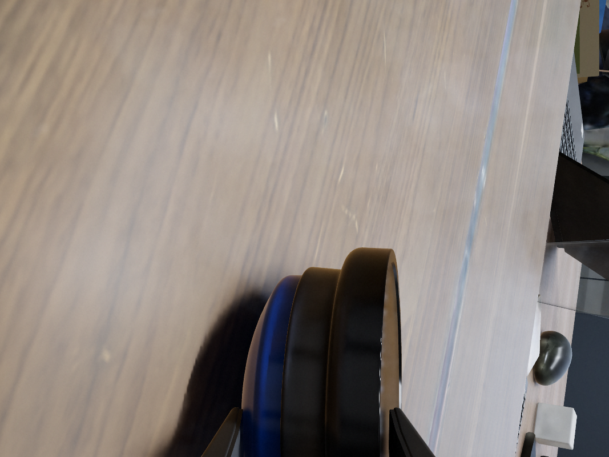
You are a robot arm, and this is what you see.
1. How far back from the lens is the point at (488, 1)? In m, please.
About 0.461 metres
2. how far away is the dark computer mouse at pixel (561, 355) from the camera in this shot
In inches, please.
About 41.2 inches
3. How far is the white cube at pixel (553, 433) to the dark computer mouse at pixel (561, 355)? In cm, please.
About 11.3 centimetres
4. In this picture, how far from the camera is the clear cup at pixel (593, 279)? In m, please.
About 0.782 metres
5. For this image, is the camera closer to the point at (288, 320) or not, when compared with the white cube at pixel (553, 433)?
Yep
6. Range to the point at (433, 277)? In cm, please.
About 39.4 centimetres
